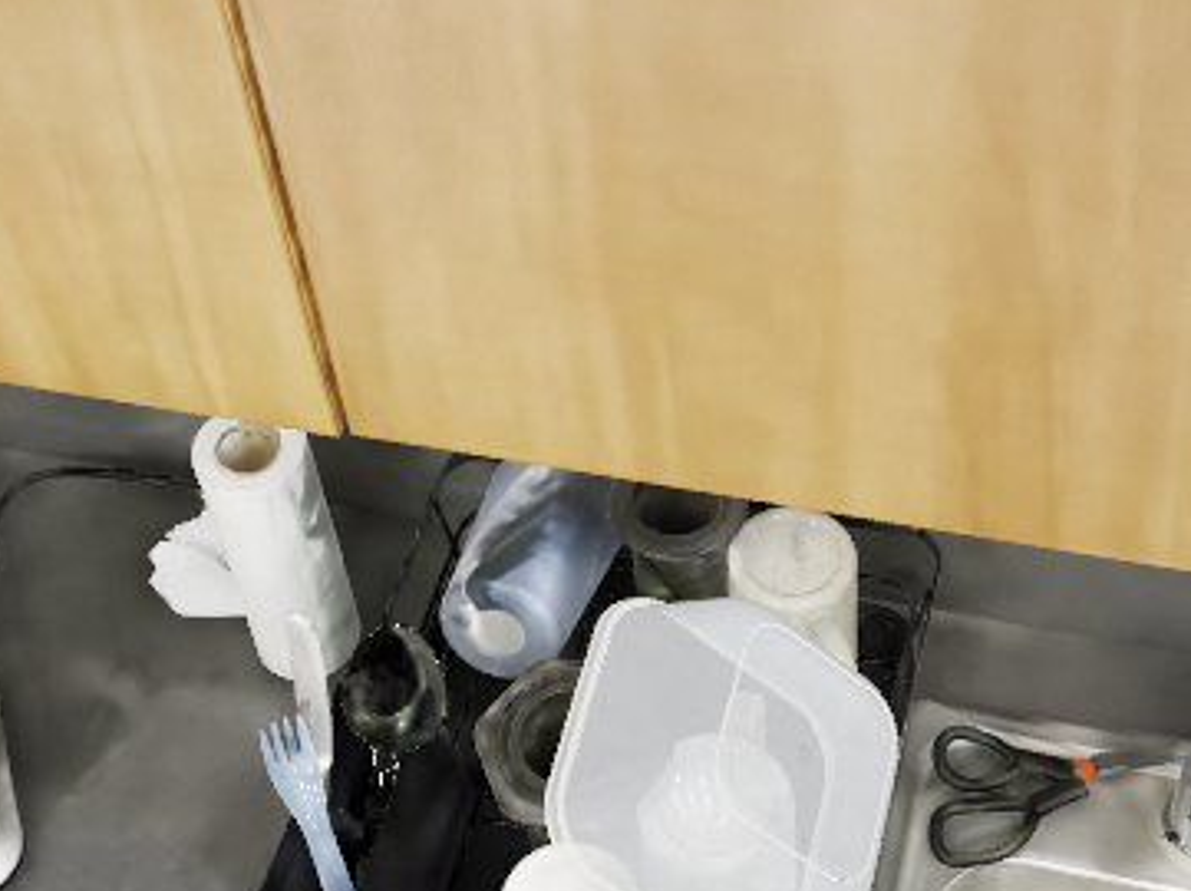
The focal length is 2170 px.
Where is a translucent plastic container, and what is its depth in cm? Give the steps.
Position in the image: (750, 839)
Endpoints: (574, 694), (877, 858)
Apparent span = √((877 − 574)² + (858 − 694)²) = 345 px
True span ≈ 17.5 cm
Depth = focal length × true span ÷ apparent span = 2170 × 17.5 ÷ 345 = 110.1 cm
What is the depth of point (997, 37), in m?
0.611
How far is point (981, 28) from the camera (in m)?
0.610
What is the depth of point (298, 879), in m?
1.165
